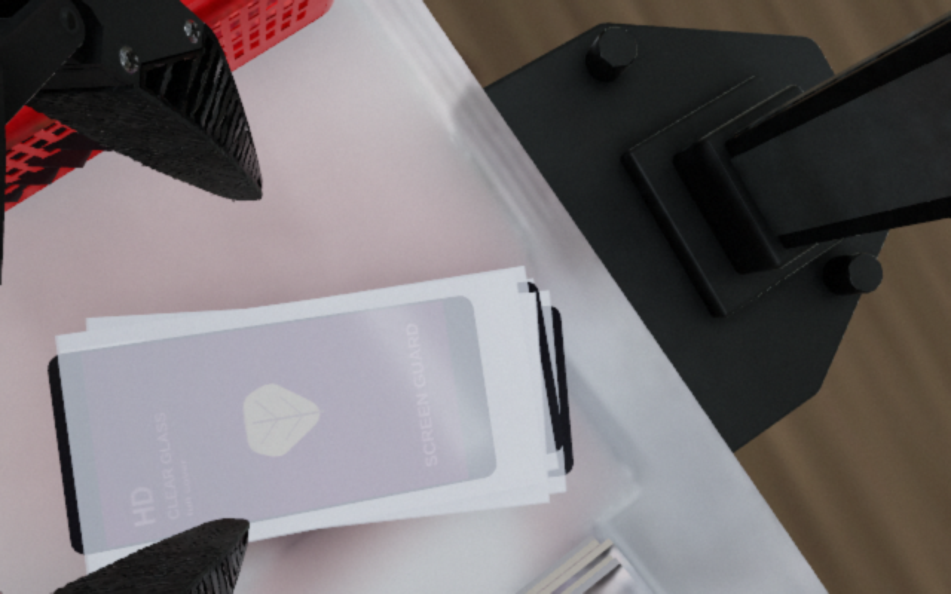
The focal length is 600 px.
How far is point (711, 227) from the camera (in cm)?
77.2
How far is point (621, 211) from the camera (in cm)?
78.9
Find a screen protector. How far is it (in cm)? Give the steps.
Pixel: (563, 419)
Endpoints: (555, 308), (569, 472)
Apparent span = sqrt((569 - 555)^2 + (472 - 308)^2) = 165 px
Physical span ≈ 7.1 cm
Depth = focal length * physical span / apparent span = 600 * 7.1 / 165 = 25.8 cm
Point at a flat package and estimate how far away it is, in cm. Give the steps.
Pixel: (546, 300)
Endpoints: (544, 291), (558, 392)
Apparent span = sqrt((558 - 544)^2 + (392 - 291)^2) = 102 px
Physical span ≈ 4.5 cm
Depth = focal length * physical span / apparent span = 600 * 4.5 / 102 = 26.5 cm
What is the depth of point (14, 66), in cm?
8.8
